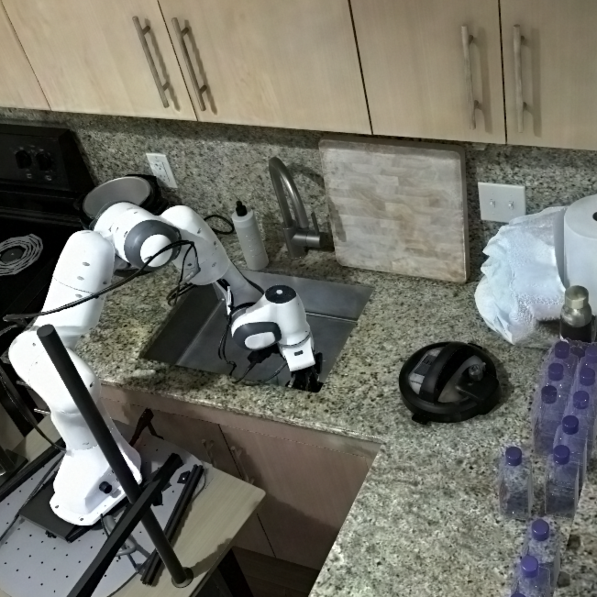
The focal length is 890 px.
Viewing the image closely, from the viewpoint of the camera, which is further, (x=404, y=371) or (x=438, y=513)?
(x=404, y=371)

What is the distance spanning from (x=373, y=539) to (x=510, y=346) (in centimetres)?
60.1

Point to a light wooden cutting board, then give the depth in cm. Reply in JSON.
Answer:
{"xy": [387, 186], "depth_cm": 220.5}

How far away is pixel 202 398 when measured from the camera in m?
2.176

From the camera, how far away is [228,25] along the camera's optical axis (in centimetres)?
176.2

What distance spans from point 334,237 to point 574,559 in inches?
44.48

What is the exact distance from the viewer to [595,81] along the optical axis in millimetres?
1511

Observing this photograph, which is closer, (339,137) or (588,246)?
(588,246)

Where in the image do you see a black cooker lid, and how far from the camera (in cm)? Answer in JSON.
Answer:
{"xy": [432, 369], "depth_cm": 195.4}

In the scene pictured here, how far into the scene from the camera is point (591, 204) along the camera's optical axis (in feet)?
6.458

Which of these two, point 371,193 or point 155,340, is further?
point 155,340

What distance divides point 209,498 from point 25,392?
83.3 centimetres

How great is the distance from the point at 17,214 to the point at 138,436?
1.034 meters

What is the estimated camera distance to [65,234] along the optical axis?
2.716 m

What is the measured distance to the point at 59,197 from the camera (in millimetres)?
2716

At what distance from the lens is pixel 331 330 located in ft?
8.152

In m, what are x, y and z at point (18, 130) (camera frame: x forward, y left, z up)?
(2.644, 0.807, 0.483)

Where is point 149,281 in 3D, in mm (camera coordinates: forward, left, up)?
(2562, 422, 46)

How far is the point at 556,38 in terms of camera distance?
149.0cm
